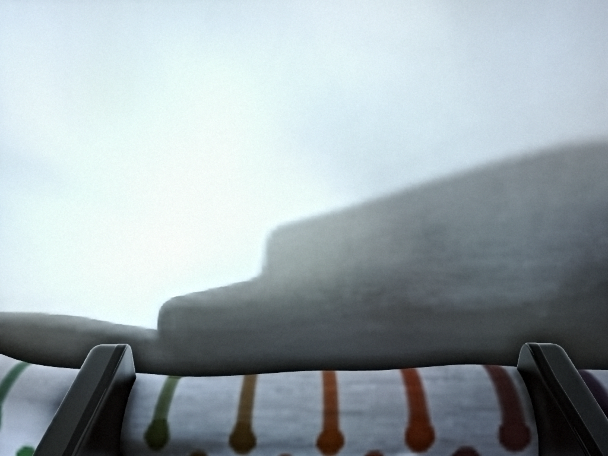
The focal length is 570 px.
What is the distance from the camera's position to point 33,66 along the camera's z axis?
9.7 centimetres

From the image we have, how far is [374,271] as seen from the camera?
0.11 metres

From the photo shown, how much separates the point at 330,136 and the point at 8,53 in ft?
0.19

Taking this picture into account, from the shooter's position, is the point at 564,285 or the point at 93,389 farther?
the point at 564,285

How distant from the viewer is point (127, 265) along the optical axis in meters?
0.11

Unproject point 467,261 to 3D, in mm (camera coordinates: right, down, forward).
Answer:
(31, 6, 108)

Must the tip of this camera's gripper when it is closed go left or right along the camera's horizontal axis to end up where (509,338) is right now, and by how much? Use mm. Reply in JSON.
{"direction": "right", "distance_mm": 38}

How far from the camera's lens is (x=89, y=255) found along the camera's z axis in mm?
109

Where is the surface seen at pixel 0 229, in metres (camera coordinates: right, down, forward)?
(-0.058, 0.000, 0.108)

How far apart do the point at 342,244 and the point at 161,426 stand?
0.145 feet

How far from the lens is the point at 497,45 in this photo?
0.09m

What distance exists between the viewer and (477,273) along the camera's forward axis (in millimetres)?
109

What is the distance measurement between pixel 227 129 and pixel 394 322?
49mm

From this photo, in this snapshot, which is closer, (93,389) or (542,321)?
(93,389)

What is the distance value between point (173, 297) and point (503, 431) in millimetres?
63

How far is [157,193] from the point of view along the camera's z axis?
0.10m

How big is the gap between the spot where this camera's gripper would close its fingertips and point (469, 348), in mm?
30

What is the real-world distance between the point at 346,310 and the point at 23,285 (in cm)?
6.4

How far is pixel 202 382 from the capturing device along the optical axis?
10.6cm

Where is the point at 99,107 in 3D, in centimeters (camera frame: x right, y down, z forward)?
(-3.6, -2.1, 9.9)

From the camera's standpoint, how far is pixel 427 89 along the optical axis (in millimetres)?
97

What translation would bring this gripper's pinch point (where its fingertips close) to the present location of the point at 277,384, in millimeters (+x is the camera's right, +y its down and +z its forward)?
(-9, 1, -11)

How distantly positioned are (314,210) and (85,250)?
4.5 cm
